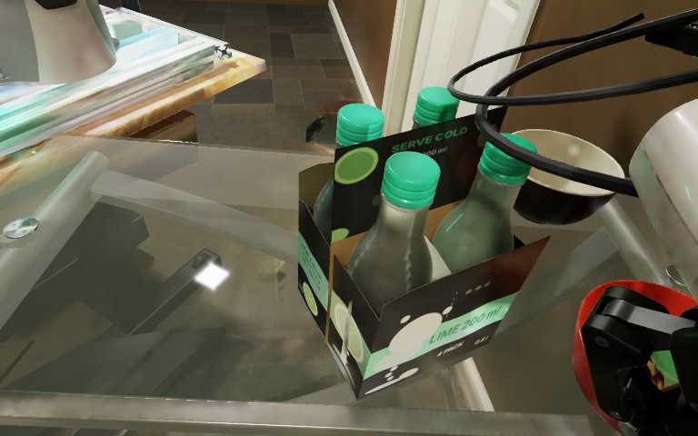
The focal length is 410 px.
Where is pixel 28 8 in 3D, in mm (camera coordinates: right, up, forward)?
(-372, 243, 473)

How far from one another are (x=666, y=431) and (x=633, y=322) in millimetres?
52

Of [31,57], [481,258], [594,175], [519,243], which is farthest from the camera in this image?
[31,57]

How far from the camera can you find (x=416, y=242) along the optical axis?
0.668 feet

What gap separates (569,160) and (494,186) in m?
0.286

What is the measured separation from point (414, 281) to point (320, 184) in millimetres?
100

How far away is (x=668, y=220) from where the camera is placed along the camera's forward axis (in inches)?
2.91

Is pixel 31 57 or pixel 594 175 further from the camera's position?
pixel 31 57

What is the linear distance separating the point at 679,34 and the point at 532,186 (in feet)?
0.715

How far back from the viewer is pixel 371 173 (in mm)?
213

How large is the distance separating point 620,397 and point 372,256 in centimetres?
12.4

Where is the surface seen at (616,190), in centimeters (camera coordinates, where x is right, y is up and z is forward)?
(7.9, 0.8, 12.0)

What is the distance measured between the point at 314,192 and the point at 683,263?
0.223 metres

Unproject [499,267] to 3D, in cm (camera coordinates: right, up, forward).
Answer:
(8.5, -2.8, 23.0)

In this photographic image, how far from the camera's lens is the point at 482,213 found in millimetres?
221

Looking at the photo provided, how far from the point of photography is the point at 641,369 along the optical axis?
187 mm

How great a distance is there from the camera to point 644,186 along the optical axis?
3.20 inches

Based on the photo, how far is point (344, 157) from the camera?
0.199 m

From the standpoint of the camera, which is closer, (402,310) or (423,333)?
(402,310)

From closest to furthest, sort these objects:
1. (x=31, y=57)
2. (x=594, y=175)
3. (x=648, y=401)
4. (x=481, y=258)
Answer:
(x=594, y=175), (x=648, y=401), (x=481, y=258), (x=31, y=57)

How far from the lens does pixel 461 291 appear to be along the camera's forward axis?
0.738ft

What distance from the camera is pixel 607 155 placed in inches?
16.01

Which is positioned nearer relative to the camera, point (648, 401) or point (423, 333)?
point (648, 401)
